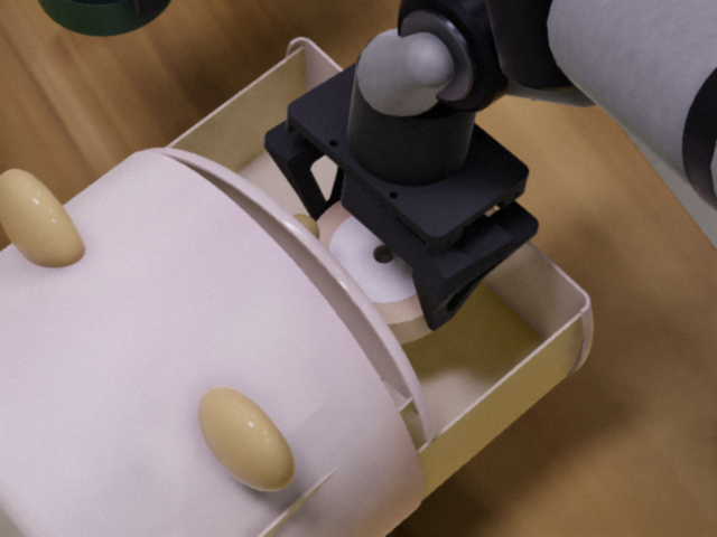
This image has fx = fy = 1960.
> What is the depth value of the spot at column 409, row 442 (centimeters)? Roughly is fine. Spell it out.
ninety-one centimetres
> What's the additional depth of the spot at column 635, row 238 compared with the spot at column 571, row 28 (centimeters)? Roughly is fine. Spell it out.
forty-six centimetres
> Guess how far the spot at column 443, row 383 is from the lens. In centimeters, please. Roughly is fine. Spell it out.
one hundred two centimetres
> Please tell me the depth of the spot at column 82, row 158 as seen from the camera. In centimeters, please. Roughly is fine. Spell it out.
one hundred twenty-one centimetres
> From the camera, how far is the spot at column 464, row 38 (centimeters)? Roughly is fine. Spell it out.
seventy-nine centimetres
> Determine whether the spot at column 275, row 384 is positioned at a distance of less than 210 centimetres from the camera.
yep
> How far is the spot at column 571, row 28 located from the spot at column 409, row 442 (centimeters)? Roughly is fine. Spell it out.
twenty-seven centimetres
